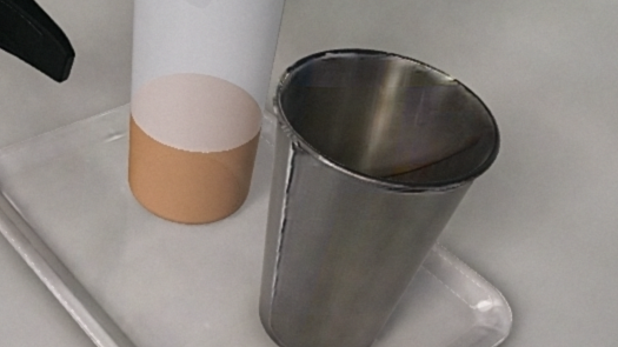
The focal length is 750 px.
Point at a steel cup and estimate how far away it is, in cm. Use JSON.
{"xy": [359, 209], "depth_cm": 26.9}
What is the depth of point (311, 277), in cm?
30.7
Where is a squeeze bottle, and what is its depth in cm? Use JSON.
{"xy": [221, 42], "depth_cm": 32.3}
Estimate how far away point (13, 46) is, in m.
0.356
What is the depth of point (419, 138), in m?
0.325
